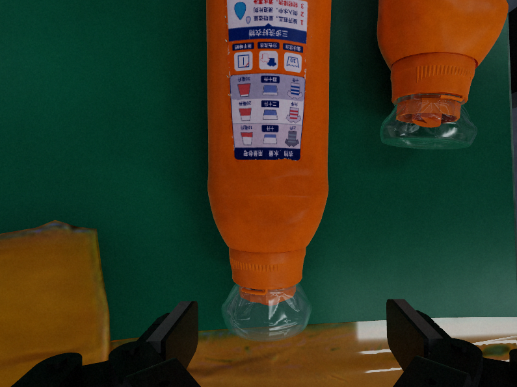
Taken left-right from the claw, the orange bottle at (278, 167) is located 0.007 m left.
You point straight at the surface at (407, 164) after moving 0.101 m right and 0.077 m up.
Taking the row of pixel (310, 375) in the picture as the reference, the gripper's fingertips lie above it.
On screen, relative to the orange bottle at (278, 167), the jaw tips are lower.
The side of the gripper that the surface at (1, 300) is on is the left.
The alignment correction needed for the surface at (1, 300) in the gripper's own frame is 0.233 m left and 0.034 m down.
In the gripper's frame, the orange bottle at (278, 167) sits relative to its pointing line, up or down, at 0.072 m up.
